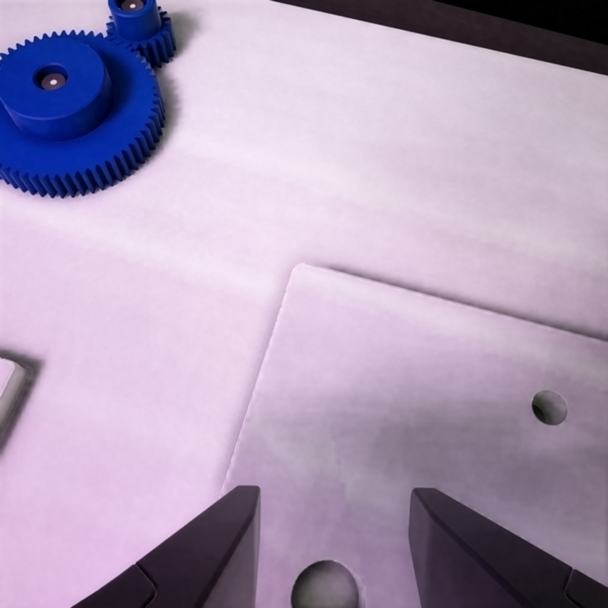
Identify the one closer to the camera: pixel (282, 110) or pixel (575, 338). pixel (575, 338)
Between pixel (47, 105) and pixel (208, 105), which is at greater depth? pixel (208, 105)
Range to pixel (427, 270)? 18.1cm
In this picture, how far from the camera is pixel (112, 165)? 18.3cm
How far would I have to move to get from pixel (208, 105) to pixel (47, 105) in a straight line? 5.3cm
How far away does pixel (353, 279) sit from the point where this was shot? 16.4cm
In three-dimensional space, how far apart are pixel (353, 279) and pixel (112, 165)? 8.5cm
